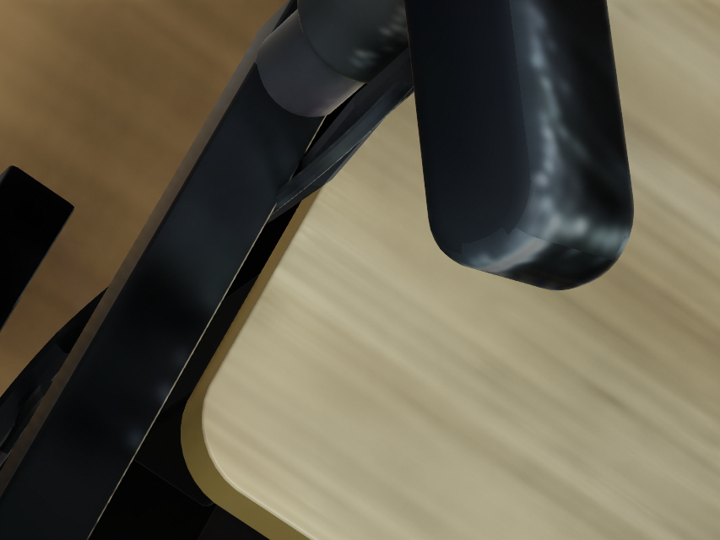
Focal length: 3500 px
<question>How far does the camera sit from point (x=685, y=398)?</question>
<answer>around 1030 mm</answer>
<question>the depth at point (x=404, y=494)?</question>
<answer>around 986 mm</answer>
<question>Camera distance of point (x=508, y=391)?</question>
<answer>around 1007 mm</answer>
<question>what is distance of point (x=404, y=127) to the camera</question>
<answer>around 1017 mm</answer>
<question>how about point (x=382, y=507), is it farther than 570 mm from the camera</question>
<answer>yes</answer>
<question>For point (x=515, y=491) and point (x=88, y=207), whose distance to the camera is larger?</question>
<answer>point (x=88, y=207)</answer>
